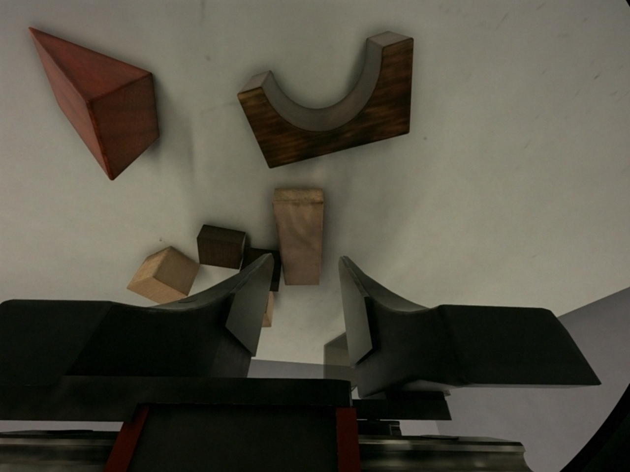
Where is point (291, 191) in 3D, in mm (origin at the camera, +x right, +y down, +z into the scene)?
(-15, -27, 137)

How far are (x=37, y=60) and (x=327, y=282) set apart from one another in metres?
0.217

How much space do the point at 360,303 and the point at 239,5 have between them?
4.87 inches

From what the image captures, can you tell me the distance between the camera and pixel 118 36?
8.9cm

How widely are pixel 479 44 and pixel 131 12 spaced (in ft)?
0.454

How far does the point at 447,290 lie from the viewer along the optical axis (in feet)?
0.772

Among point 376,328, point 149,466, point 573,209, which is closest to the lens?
point 149,466

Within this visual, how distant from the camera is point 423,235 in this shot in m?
0.175

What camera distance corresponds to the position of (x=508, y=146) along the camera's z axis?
125 millimetres

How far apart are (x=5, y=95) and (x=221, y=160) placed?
0.095 meters

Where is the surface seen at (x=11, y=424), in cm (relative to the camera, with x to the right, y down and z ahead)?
(-41.1, 25.5, 30.2)

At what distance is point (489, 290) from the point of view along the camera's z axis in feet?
0.778

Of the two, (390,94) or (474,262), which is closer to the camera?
(390,94)

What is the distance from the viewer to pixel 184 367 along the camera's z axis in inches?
2.39

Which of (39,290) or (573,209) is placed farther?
(39,290)

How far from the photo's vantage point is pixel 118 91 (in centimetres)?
7.9

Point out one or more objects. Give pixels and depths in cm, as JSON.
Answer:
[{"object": "reddish brown triangular wooden block", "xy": [108, 89], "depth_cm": 7.6}, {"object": "dark brown wooden block", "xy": [386, 65], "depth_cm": 7.3}, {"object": "light wooden cube", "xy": [166, 274], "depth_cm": 16.5}, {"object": "long light wooden block", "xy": [298, 221], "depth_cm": 14.1}]

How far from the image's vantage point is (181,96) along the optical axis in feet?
0.342
